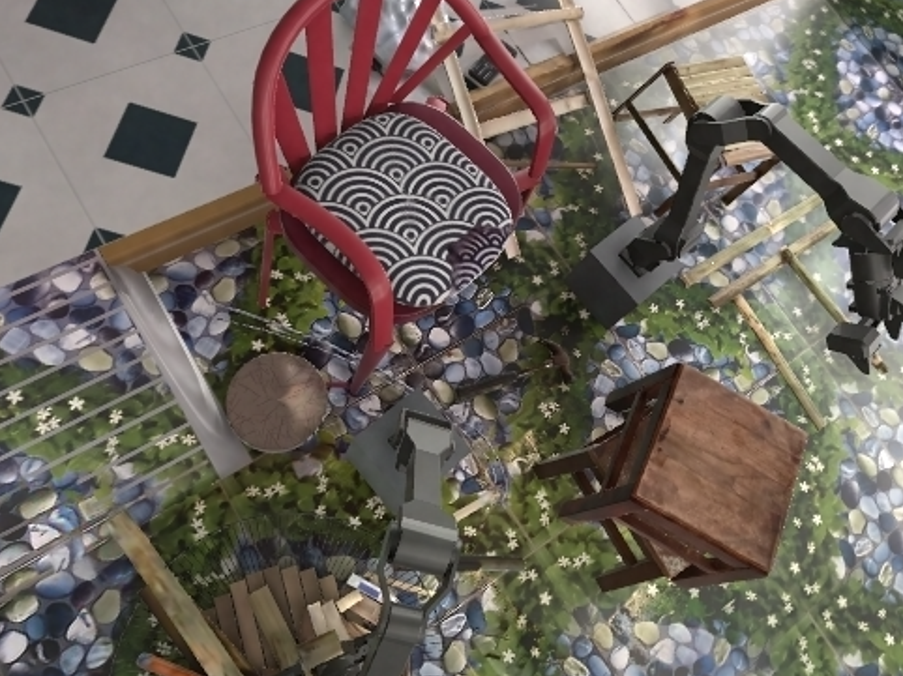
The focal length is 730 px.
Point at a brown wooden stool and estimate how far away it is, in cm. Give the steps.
Location: (688, 482)
Edge pixels: (655, 544), (739, 393)
Size in the image = √((739 - 655)² + (544 - 393)²) = 173 px
Actual size ≈ 26.2 cm
Depth = focal length × actual size / size in the image = 730 × 26.2 / 173 = 110.6 cm
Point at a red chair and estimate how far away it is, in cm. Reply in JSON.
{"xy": [431, 113], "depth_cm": 123.5}
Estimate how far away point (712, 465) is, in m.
1.054
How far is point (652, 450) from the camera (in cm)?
104.0
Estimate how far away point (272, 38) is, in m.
0.890
